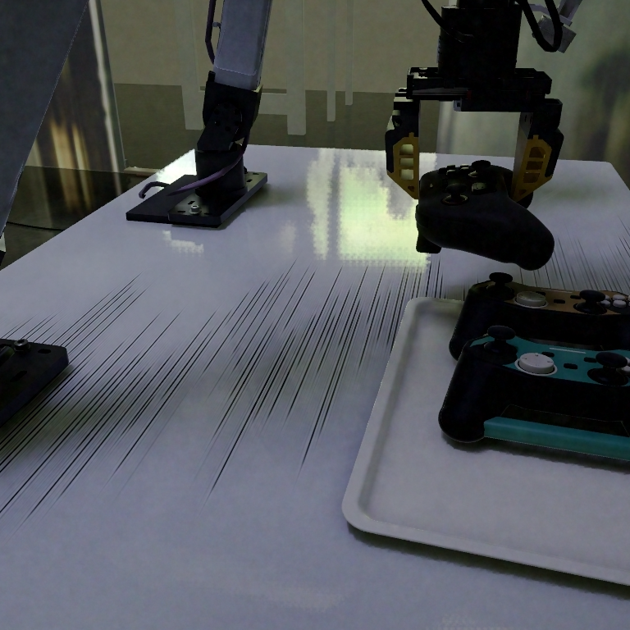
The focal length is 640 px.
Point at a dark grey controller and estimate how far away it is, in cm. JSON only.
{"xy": [469, 192], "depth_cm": 50.6}
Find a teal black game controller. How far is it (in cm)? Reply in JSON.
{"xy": [597, 377], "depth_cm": 39.9}
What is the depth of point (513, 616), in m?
0.310
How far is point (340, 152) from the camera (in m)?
1.112
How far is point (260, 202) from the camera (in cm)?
87.2
